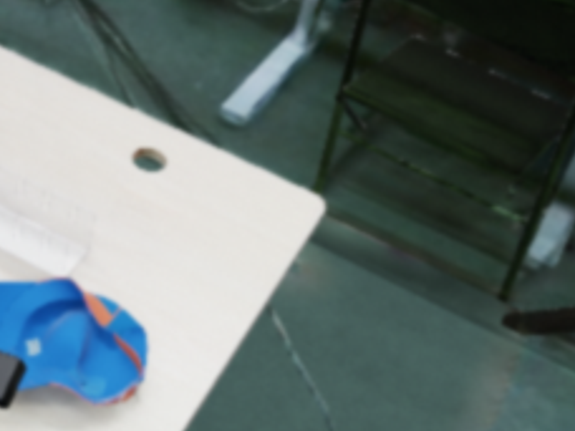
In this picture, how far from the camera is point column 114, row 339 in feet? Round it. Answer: Roughly 5 ft.
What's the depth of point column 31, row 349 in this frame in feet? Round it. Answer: Roughly 5 ft.
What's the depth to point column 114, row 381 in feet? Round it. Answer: Roughly 5 ft.
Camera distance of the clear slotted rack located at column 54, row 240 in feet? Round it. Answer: Roughly 5 ft.
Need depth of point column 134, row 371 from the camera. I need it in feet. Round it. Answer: Roughly 5 ft.
